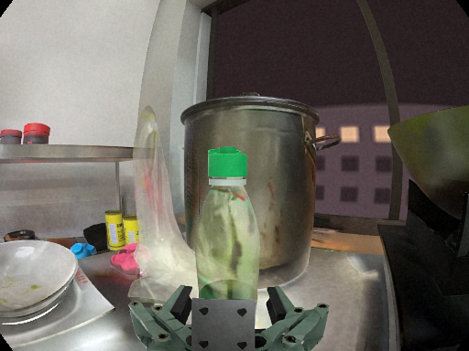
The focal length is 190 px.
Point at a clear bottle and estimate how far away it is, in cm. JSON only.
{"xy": [223, 273], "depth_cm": 14.4}
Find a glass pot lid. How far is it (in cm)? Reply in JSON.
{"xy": [256, 96], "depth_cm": 27.9}
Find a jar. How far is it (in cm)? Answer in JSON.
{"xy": [41, 133], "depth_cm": 37.0}
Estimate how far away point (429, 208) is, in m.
0.217
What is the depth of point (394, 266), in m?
0.163
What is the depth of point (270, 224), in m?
0.298
